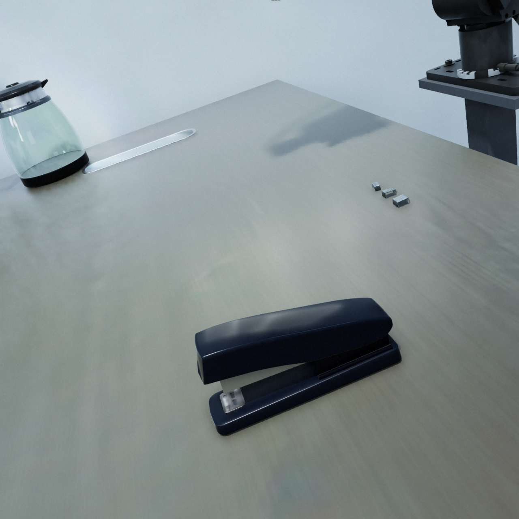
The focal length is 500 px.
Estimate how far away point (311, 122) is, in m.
0.788
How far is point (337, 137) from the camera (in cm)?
69.1
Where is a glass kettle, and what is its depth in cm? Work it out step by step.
Position in the image: (39, 158)
Edges: (4, 147), (66, 116)
Span in the image = √((66 − 4)² + (147 − 116)²) = 69 px
Actual span ≈ 12.4 cm
Distance = focal length × actual span ÷ span in the image = 500 × 12.4 ÷ 69 = 89.9 cm
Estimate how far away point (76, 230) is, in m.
0.673
